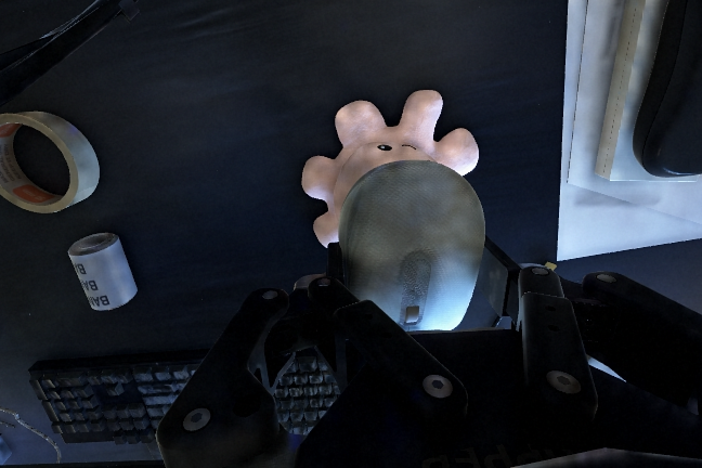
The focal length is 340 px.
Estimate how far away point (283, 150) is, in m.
0.337
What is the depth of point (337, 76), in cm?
30.8
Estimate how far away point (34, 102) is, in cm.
32.4
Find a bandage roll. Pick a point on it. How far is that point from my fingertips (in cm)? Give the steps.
Where the fingertips would meet: pixel (404, 252), depth ≈ 16.8 cm
Bandage roll: pixel (100, 271), depth ≈ 35.2 cm
Forward = object depth - fingertip depth = 35.2 - 16.8 = 18.4 cm
Right of the fingertips ≈ -27.9 cm
Down from the fingertips ≈ 3.0 cm
Total distance = sqrt(forward^2 + right^2 + down^2) = sqrt(18.4^2 + (-27.9)^2 + 3.0^2) = 33.6 cm
